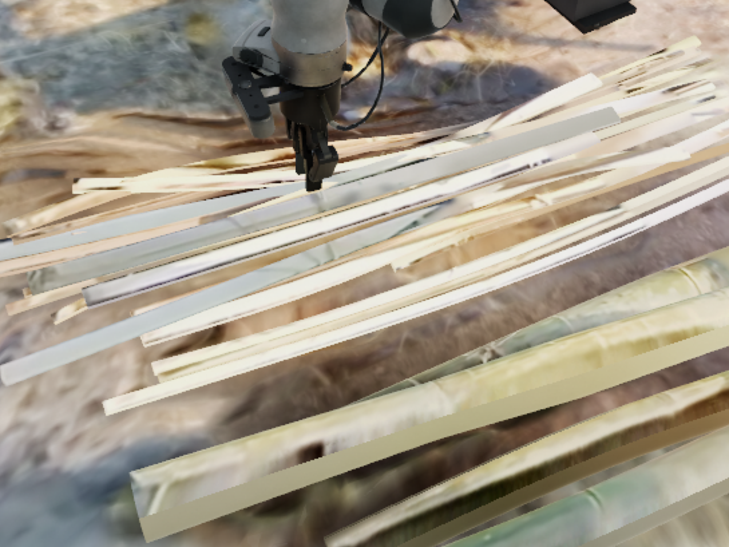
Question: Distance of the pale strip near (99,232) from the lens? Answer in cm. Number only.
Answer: 105.9

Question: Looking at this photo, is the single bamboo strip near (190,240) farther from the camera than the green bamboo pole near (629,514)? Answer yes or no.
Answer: yes

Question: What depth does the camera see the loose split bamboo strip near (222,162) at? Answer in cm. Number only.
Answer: 114.5

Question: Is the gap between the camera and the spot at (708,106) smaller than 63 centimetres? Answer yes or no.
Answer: no

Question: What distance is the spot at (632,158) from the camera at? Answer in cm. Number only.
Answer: 119.8

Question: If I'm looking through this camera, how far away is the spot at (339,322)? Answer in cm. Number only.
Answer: 102.7

